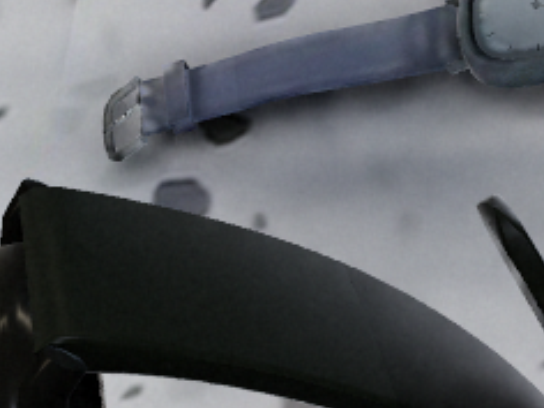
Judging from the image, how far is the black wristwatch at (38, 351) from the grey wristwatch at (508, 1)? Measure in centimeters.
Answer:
Around 28.6 cm
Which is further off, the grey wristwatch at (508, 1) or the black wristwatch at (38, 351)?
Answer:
The grey wristwatch
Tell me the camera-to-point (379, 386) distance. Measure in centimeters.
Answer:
Around 11.0 cm
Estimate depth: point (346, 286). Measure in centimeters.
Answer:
Around 12.0 cm
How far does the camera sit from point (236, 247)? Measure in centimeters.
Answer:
Around 11.7 cm
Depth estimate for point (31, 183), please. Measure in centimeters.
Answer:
Around 11.7 cm
